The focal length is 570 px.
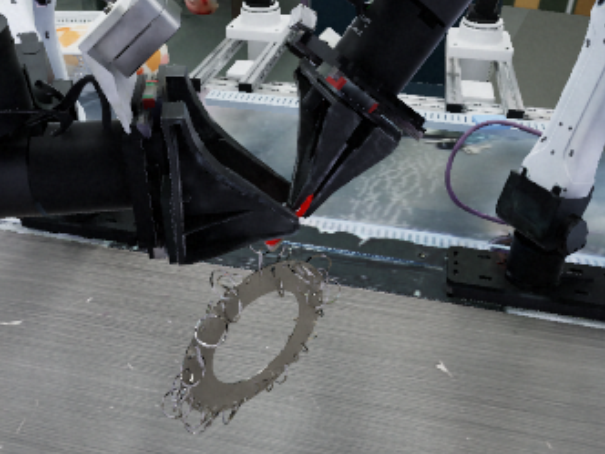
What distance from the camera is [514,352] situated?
65.3 cm

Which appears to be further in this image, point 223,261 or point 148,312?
point 223,261

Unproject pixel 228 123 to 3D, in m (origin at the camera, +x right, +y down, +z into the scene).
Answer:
(-0.141, -0.200, 1.077)

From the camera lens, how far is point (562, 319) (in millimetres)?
694

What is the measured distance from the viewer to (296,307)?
704mm

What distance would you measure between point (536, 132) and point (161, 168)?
507 millimetres

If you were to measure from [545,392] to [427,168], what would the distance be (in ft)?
1.430

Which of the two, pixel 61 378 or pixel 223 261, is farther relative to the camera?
pixel 223 261

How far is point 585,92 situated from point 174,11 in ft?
1.439

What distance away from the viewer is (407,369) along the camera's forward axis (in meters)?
0.634

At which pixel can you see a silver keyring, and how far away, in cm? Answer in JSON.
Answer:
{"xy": [194, 392], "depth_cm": 43.4}

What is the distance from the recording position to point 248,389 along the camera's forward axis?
1.594 ft

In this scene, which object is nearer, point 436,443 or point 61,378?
point 436,443

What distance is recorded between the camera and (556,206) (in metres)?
0.593

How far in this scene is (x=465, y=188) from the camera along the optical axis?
2.971 feet

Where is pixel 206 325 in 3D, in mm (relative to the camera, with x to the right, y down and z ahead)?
(-67, 67, 404)

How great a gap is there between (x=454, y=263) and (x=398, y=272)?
72 mm

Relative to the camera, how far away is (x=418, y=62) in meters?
0.381
